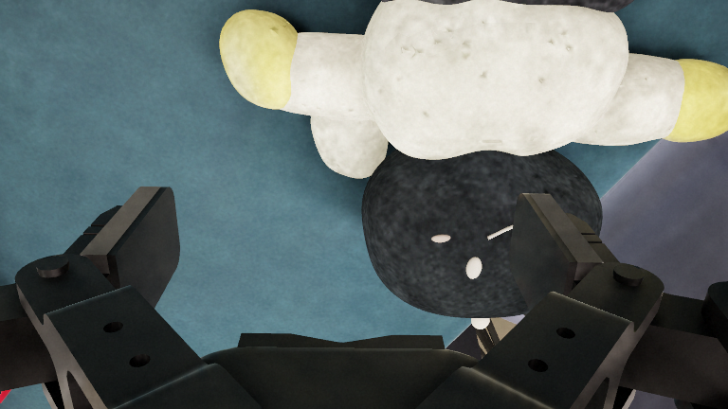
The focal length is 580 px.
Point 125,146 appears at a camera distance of 24 cm.
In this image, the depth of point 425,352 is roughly 8 cm.
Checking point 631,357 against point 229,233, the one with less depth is point 631,357.
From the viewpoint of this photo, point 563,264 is 11 cm away.
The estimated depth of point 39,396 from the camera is 34 cm.
